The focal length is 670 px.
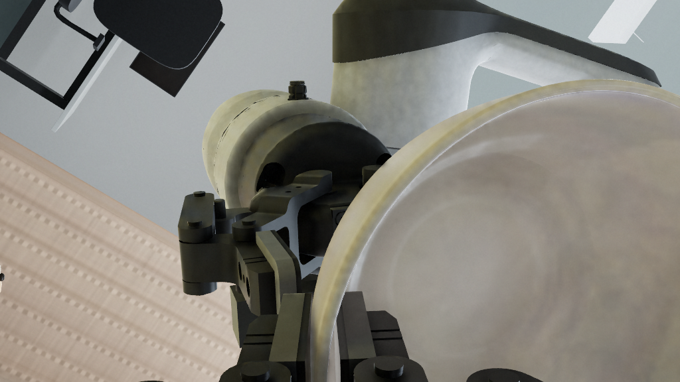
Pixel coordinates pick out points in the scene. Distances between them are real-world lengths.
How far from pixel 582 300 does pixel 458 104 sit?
25.8 cm

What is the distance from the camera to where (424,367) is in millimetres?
193

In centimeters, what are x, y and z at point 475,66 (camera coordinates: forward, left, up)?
(45.0, -9.2, 8.4)

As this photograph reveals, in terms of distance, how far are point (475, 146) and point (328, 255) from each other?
0.185 feet

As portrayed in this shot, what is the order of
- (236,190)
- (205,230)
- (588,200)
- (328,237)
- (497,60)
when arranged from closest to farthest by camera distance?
(588,200) → (205,230) → (328,237) → (236,190) → (497,60)

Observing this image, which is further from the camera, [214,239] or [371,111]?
[371,111]

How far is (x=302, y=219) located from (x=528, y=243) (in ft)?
0.317

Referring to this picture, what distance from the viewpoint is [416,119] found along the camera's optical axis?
16.78 inches

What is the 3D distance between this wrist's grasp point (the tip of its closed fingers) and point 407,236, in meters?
0.045

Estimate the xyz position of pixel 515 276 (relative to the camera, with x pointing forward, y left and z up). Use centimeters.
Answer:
(19.7, -5.2, -2.5)

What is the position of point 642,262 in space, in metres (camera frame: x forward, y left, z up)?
(0.189, -0.086, -0.020)

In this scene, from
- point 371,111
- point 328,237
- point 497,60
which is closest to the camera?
point 328,237

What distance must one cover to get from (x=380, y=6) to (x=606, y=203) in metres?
0.262

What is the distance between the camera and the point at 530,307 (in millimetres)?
201

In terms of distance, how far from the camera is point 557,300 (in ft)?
0.659

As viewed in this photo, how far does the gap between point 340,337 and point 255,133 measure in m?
0.229

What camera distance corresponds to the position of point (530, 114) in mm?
163

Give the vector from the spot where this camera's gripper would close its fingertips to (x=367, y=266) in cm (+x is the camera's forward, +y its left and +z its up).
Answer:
(2.8, -1.1, 1.4)

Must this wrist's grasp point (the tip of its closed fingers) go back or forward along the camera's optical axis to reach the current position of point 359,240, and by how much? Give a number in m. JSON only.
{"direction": "back", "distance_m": 0.028}

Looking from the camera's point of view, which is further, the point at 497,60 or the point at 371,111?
the point at 497,60

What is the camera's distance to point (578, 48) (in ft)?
1.545

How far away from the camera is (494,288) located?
19.5cm

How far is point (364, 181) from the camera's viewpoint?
0.948ft

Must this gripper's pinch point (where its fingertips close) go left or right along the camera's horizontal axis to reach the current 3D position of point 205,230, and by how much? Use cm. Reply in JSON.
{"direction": "left", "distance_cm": 4.3}

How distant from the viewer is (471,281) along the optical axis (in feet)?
0.630

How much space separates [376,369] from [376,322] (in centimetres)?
3.4
